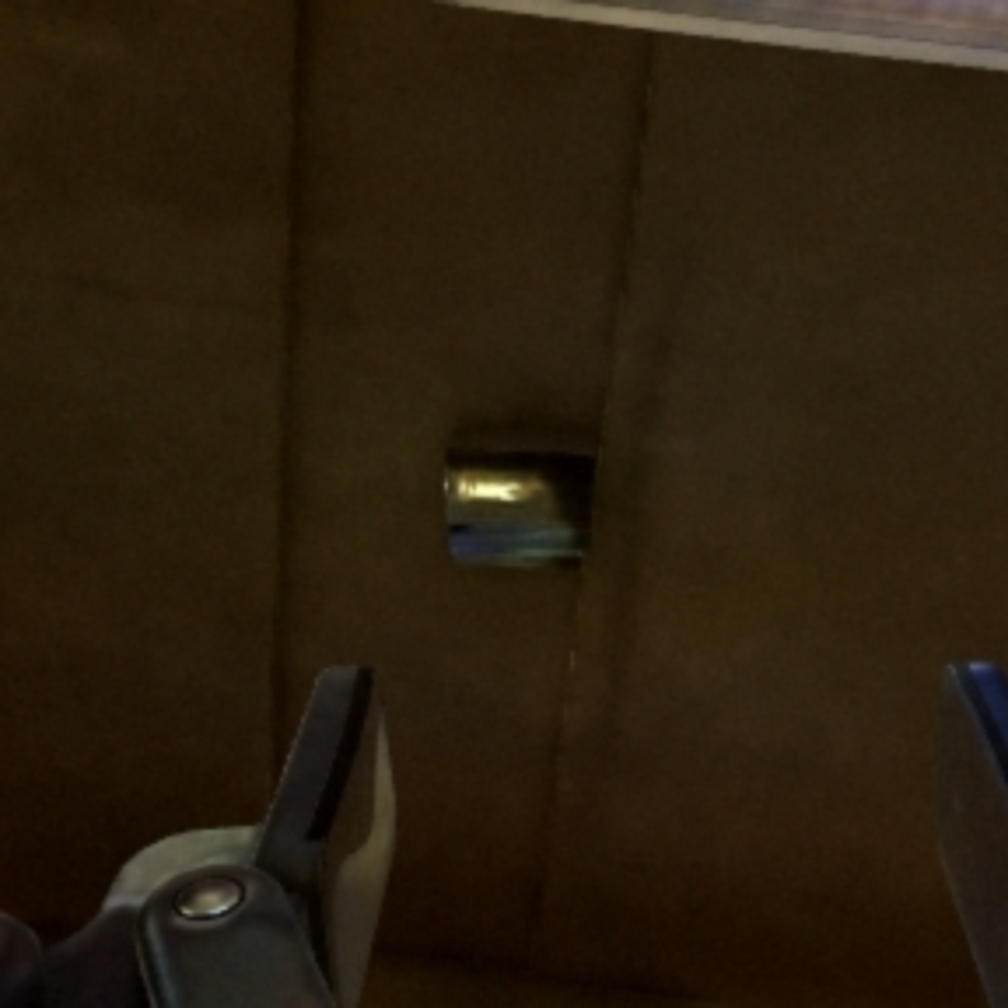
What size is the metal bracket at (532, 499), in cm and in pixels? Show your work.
Real size ≈ 4.3 cm
Endpoints: (445, 495), (594, 502)
Apparent size = √((594 − 445)² + (502 − 495)²) = 149 px
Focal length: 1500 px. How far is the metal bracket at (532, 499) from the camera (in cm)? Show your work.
Depth = focal length × real size / apparent size = 1500 × 4.3 / 149 = 43.3 cm
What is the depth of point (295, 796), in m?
0.134
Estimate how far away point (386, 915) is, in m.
0.522
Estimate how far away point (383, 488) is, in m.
0.455
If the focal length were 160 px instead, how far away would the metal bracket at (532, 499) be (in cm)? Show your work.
Depth = focal length × real size / apparent size = 160 × 4.3 / 149 = 4.6 cm
